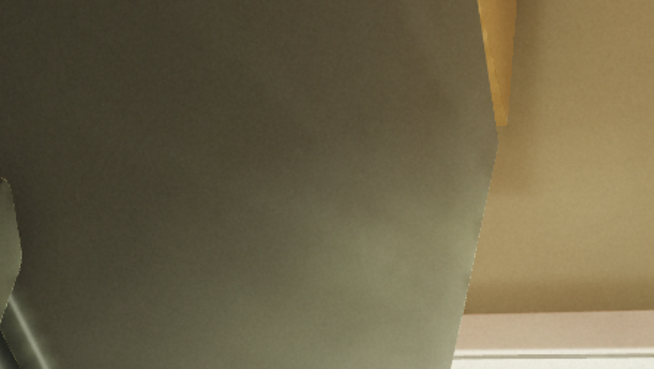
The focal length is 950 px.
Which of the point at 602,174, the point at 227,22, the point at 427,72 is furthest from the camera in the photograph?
the point at 602,174

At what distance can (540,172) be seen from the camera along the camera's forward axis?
1.478 m

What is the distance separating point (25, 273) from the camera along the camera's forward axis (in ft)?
0.394

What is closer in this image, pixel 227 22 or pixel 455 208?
pixel 227 22

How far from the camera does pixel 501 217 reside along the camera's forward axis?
144.1 centimetres

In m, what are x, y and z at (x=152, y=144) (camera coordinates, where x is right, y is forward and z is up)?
(-0.027, 0.151, 0.006)

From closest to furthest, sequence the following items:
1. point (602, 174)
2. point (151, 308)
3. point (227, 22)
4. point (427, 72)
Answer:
point (151, 308) → point (227, 22) → point (427, 72) → point (602, 174)

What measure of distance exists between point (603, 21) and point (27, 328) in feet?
5.459

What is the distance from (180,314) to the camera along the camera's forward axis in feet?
0.516

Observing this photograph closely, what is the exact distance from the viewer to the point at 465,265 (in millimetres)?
383

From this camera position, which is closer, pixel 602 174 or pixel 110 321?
pixel 110 321

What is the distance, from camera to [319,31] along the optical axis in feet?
0.750

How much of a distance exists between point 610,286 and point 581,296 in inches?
1.68

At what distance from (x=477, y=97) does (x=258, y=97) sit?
0.820ft

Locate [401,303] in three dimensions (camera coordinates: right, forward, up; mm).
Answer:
(23, 287, -36)

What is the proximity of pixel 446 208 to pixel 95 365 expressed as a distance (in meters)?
0.234

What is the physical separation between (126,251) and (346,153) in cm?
10.8

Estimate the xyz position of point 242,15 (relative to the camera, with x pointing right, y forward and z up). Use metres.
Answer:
(-0.017, 0.186, 0.033)

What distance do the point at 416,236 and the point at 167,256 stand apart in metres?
0.164

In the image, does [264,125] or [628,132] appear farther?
[628,132]

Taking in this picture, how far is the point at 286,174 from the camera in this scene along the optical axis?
204 mm

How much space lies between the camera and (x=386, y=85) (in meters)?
0.283

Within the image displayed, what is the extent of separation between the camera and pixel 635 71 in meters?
1.563
